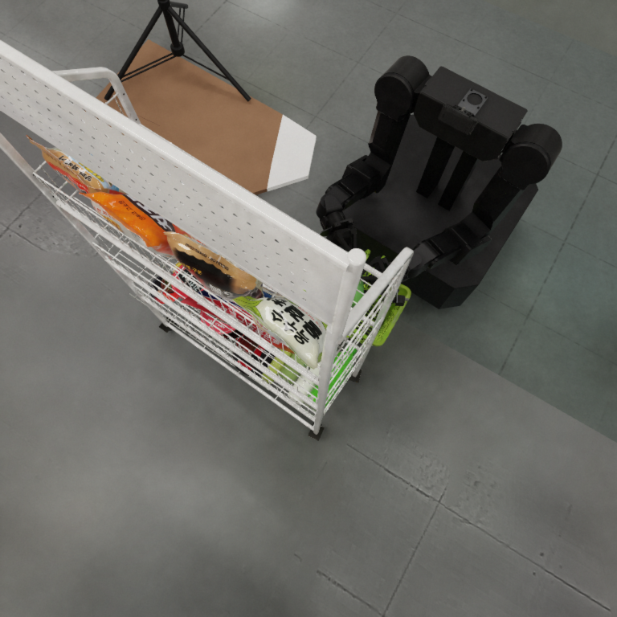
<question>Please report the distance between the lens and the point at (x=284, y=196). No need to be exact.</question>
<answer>206 cm</answer>
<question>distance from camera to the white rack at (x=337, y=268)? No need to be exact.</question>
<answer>40 cm</answer>
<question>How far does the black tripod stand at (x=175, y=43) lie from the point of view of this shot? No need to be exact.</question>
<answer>215 cm</answer>
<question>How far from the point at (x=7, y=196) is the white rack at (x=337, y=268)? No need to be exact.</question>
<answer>217 cm</answer>
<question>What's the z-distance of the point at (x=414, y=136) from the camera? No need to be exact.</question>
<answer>188 cm</answer>
